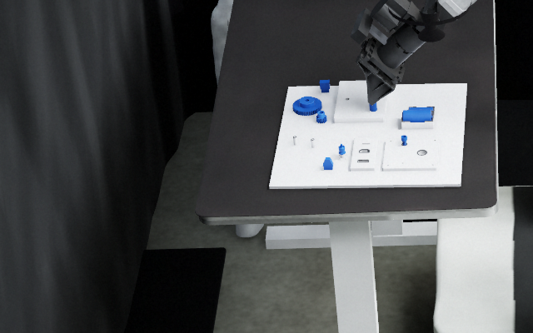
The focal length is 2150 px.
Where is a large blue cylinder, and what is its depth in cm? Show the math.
Pixel: (420, 118)
Endpoints: (403, 116), (432, 116)
Size in the image = 432 - 403 = 29 px
True size ~ 6.0 cm
Depth = focal length * true size / size in the image = 2150 * 6.0 / 29 = 444.8 cm
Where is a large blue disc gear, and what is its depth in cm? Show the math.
Pixel: (302, 103)
Endpoints: (292, 106), (322, 106)
Size in the image = 322 - 292 = 30 px
True size ~ 6.3 cm
Depth = focal length * true size / size in the image = 2150 * 6.3 / 30 = 451.5 cm
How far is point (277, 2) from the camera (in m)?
4.962
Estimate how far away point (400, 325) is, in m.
5.324
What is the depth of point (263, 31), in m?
4.857
